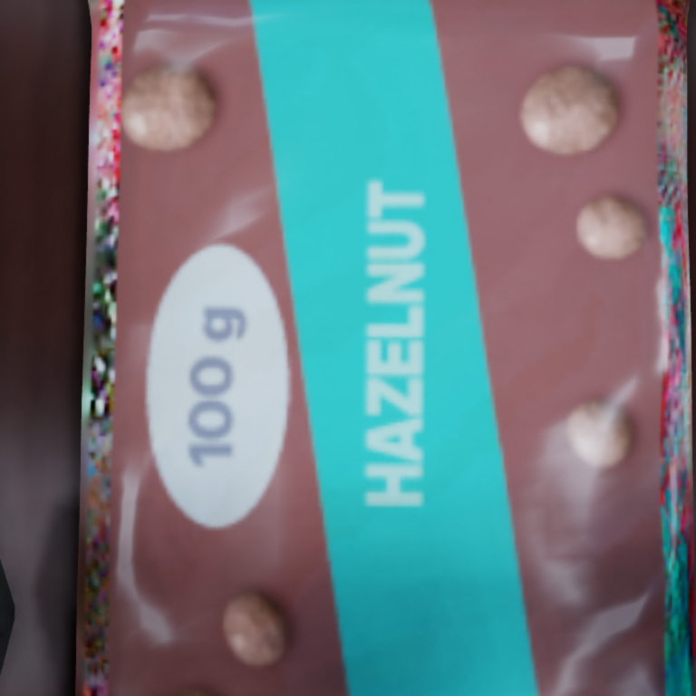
By how much, and which way, is the spot at (x=88, y=99) off to the side of the gripper? Tell me briefly.
Close to 4.2 centimeters to the left.
whats the distance gripper tips -> the spot at (x=593, y=274)
Tell me briefly.
Around 5.1 centimeters, I'd say.
To point my fingers straight at the spot at (x=486, y=38), up or down in my image? Tell me briefly.
Up, toward the spot at (x=486, y=38).
Estimate how far from the lens the spot at (x=486, y=38) is. Tell me briefly.
Close to 10.9 centimeters.
Given the gripper's current pointing direction, how far ahead of the fingertips is the spot at (x=88, y=99)? Tell me briefly.
4.5 centimeters more.
Need the left-right offset of the spot at (x=486, y=38) wrt the fingertips. Answer in a sentence.
I'd say 1.7 centimeters to the right.
